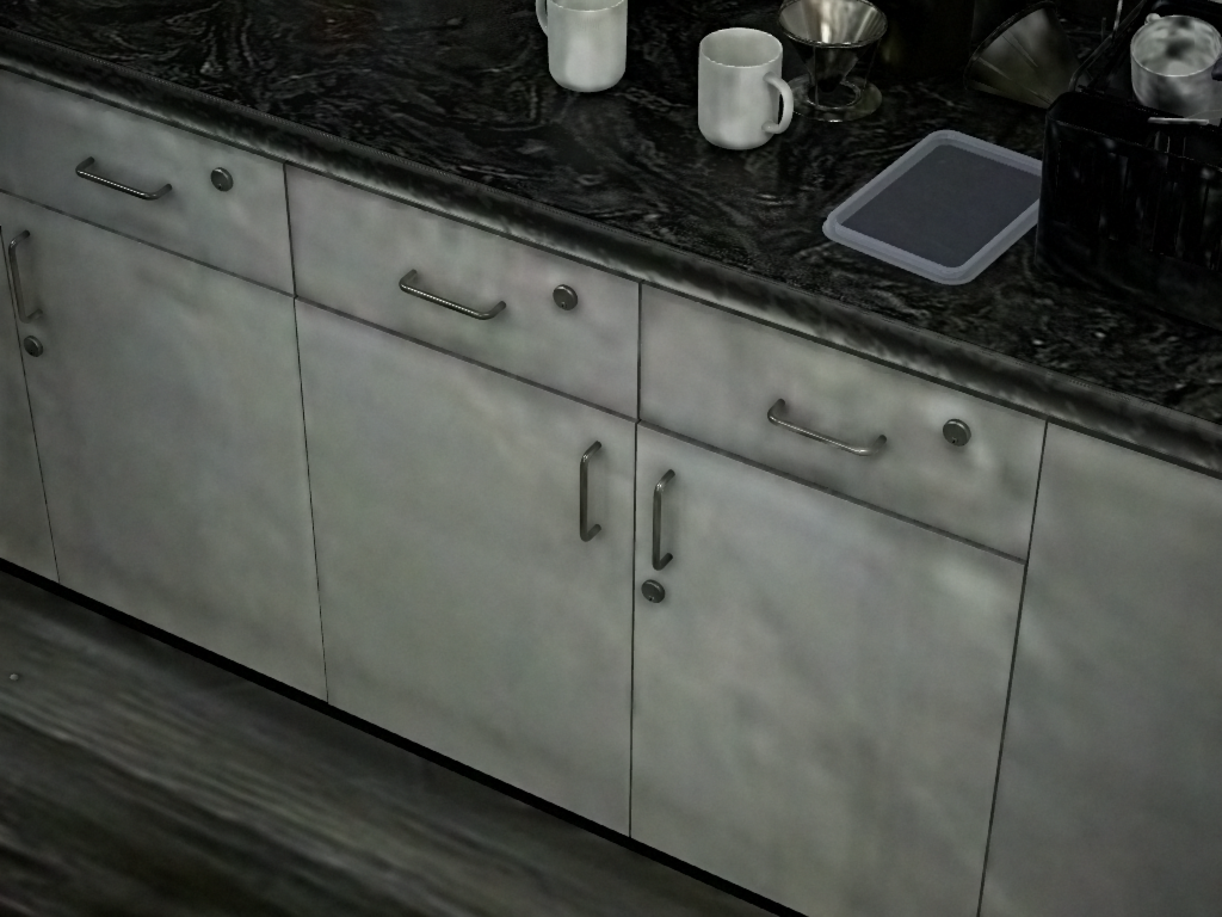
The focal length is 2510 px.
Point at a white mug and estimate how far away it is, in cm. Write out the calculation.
Position in the image: (735, 67)
Edge pixels: (745, 28), (745, 149)
Size in the image = 149 − 28 = 121 px
True size ≈ 11.4 cm
Distance from the camera = focal length × true size / size in the image = 2510 × 11.4 / 121 = 236.5 cm
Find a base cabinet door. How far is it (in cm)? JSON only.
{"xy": [776, 675], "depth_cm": 244.0}
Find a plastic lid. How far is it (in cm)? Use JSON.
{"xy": [958, 184], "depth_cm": 229.6}
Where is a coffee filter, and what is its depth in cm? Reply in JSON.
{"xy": [1032, 73], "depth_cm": 236.2}
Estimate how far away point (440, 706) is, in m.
2.750
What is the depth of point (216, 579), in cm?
284.9
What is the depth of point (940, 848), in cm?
244.6
